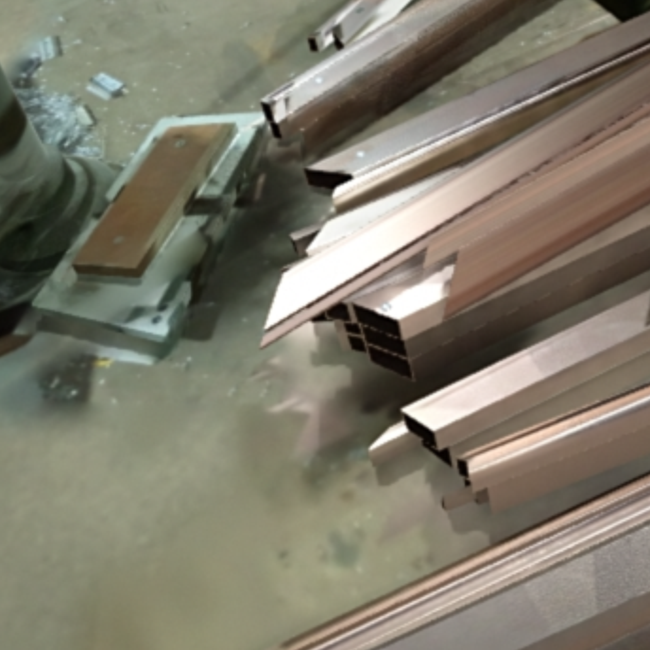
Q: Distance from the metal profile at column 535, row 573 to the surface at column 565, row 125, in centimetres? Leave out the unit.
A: 37.3
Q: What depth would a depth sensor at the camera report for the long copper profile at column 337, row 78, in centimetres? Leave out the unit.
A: 99.5
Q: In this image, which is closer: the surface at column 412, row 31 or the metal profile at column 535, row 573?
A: metal profile at column 535, row 573
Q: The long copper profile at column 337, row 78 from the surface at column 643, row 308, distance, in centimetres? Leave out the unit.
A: 38.5
